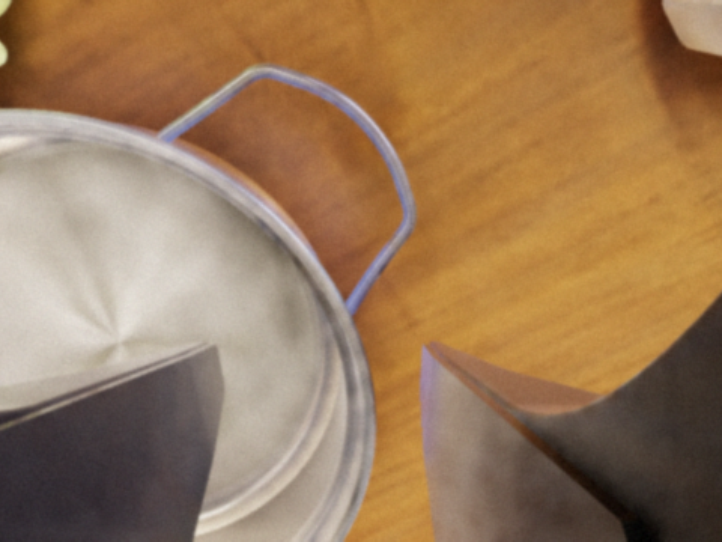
Q: Which object, the spot at 578,458 or the spot at 100,268, has more distance to the camera?
A: The spot at 100,268.
Q: What depth does the camera see the spot at 191,222 at, in centimeters? Roughly is fine.
A: ~14cm.
Q: Guess how far the spot at 27,350 is from the lens. (in centimeters) Roughly is fine.
A: ~15cm.
Q: The spot at 486,461 is how far from the camera, in centimeters? Roughly is fine.
A: ~7cm.
